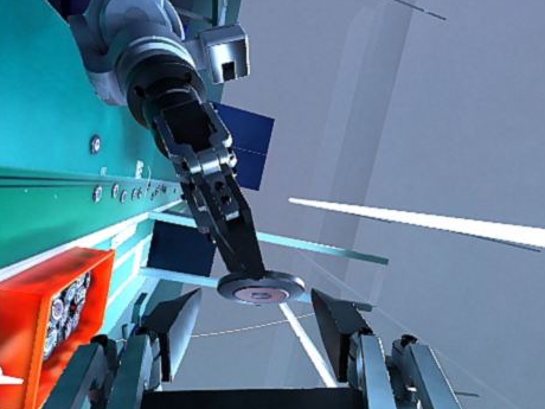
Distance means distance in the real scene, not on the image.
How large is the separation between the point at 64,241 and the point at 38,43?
0.41m

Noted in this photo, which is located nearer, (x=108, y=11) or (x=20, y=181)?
(x=108, y=11)

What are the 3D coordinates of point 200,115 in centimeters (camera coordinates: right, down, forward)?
(-4.6, -5.5, 18.2)

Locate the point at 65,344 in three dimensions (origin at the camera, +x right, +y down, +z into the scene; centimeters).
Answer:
(-47.8, 32.4, 61.8)

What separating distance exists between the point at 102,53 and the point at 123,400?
317 mm

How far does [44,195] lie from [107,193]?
13.53 inches

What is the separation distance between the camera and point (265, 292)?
0.16 m

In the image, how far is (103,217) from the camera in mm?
872

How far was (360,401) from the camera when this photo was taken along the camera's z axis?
0.222ft

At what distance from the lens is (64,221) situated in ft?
2.06

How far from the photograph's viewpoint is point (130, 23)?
26.5 centimetres

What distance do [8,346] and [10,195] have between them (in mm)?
239

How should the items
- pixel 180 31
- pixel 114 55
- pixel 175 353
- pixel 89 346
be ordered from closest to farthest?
pixel 89 346 → pixel 175 353 → pixel 114 55 → pixel 180 31

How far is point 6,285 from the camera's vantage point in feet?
1.42

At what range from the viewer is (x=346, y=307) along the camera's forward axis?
0.405 feet

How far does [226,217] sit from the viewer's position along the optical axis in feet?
0.49

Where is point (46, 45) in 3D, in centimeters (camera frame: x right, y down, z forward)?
(-36.8, -25.5, 46.9)

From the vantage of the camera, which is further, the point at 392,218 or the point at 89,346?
the point at 392,218

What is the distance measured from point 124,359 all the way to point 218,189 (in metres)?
0.10

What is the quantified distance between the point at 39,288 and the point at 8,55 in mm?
346

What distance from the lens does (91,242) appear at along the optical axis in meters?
0.80

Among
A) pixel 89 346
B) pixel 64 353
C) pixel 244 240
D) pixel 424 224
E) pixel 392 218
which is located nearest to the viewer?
pixel 89 346

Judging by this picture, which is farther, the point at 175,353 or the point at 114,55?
the point at 114,55
